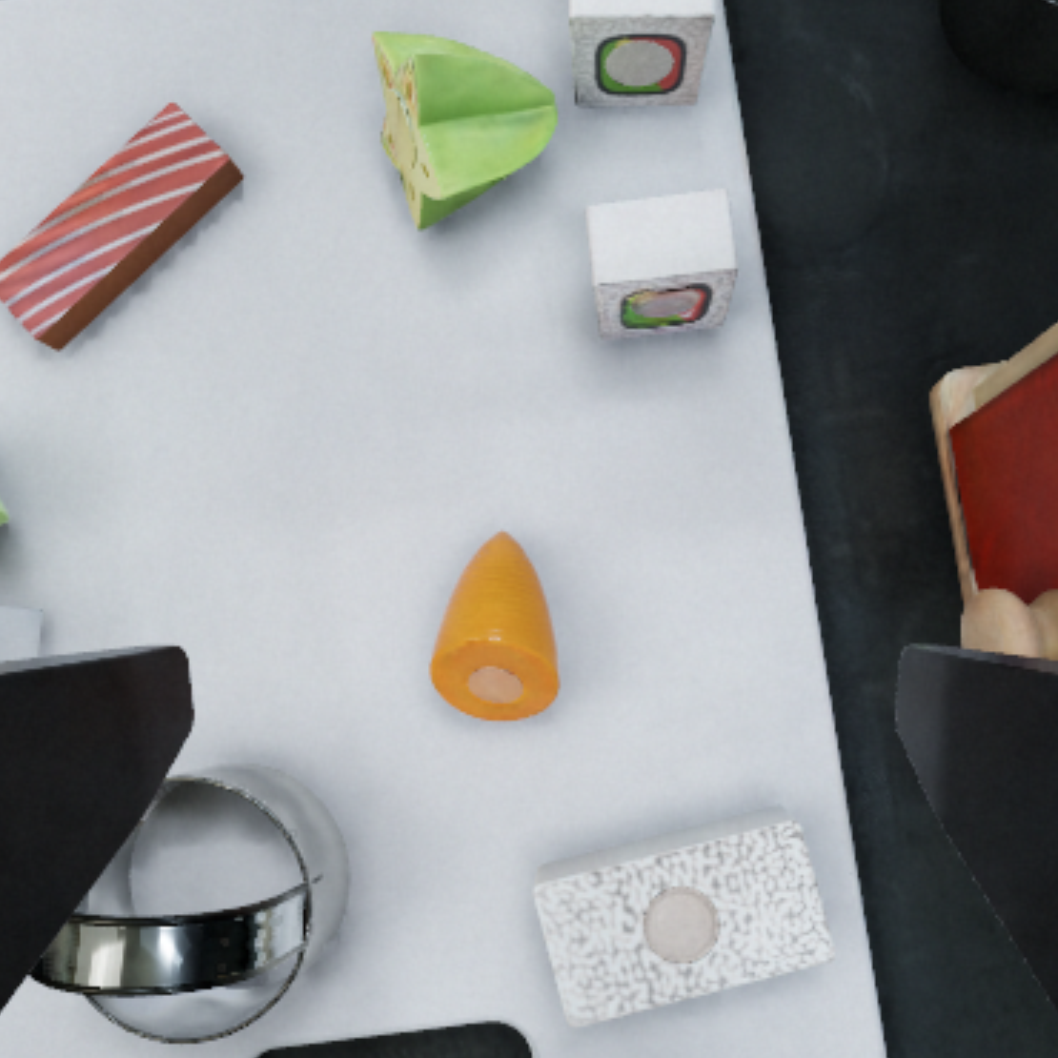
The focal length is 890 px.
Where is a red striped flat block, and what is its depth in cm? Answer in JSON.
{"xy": [152, 218], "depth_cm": 25.0}
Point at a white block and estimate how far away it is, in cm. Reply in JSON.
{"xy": [733, 876], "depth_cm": 22.6}
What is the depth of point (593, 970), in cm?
22.5
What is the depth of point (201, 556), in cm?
25.7
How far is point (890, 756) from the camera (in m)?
0.254
